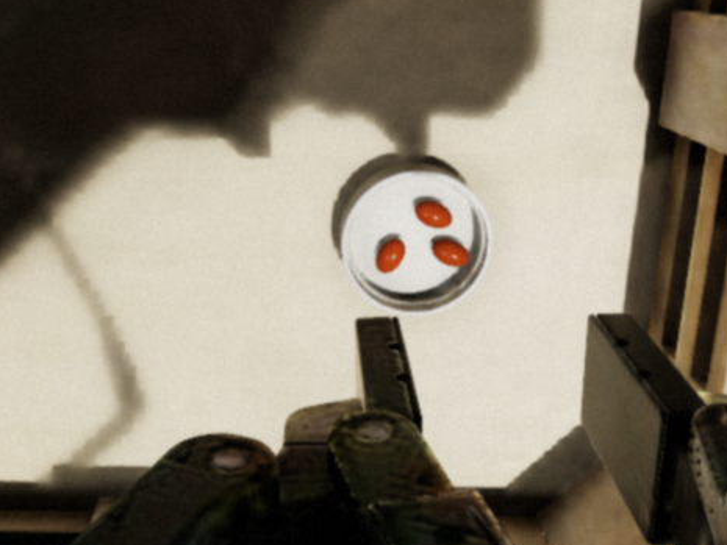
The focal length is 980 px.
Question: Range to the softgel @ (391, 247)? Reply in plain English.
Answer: From where the picture was taken, the softgel @ (391, 247) is about 0.262 m away.

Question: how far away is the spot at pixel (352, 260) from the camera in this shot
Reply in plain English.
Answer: Measured from the camera, the spot at pixel (352, 260) is 0.264 m away.

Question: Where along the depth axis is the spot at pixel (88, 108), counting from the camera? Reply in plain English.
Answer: Along the camera's viewing axis, the spot at pixel (88, 108) is 0.252 m out.

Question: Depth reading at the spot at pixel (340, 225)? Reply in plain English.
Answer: The spot at pixel (340, 225) lies at roughly 0.267 m from the camera.

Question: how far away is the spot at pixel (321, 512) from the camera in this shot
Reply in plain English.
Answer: The estimated depth of the spot at pixel (321, 512) from the camera is 0.118 m.

